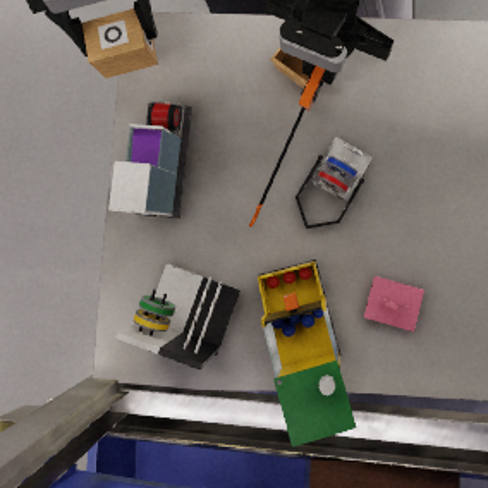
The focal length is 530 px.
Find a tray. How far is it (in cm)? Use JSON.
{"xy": [344, 148], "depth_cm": 77.1}
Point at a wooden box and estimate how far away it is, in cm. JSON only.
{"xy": [110, 43], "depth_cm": 69.5}
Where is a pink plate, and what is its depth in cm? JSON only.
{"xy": [399, 306], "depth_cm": 70.7}
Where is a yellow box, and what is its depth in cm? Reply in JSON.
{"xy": [313, 358], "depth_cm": 70.5}
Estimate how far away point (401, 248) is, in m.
0.760
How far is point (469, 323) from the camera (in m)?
0.746
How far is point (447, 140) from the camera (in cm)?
77.5
